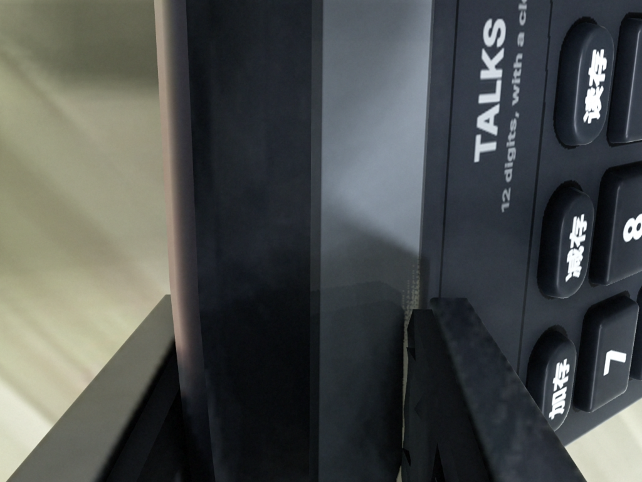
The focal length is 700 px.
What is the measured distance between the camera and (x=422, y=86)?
0.069 m

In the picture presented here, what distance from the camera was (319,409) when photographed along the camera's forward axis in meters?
0.061

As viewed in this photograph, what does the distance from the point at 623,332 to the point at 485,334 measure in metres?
0.058

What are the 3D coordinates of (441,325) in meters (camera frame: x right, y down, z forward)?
(0.012, 0.008, 0.068)

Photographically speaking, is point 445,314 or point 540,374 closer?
point 445,314

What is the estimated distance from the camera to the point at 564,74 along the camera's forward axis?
0.089 metres

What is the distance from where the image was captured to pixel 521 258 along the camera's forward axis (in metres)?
0.093

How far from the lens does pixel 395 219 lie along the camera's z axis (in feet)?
0.225

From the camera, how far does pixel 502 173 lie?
8.6 centimetres

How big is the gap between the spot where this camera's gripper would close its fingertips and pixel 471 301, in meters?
0.025

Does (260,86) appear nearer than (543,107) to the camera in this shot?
Yes

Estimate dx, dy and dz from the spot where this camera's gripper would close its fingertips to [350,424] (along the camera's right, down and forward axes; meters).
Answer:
(0.004, -0.001, -0.011)

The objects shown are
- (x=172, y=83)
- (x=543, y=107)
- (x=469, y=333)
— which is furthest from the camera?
(x=543, y=107)

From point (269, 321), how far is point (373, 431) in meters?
0.026

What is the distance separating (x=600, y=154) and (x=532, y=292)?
2.2cm

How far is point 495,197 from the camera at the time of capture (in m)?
0.086

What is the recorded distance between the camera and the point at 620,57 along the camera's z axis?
97mm

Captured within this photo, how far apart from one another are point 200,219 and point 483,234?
0.164ft

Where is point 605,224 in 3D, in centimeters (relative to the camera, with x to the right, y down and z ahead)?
(4.2, -0.2, 10.3)

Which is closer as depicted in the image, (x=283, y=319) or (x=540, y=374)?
(x=283, y=319)

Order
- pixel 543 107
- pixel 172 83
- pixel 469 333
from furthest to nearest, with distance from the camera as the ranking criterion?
pixel 543 107, pixel 469 333, pixel 172 83

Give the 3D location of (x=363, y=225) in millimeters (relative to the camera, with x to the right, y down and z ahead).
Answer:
(4, -1, 62)

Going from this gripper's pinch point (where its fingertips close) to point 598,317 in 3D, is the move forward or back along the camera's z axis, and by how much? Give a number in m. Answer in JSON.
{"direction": "forward", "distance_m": 0.030}

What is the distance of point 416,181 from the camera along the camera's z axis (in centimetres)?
7.1

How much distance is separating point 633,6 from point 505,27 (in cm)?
2.9

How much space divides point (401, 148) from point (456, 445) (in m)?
0.029
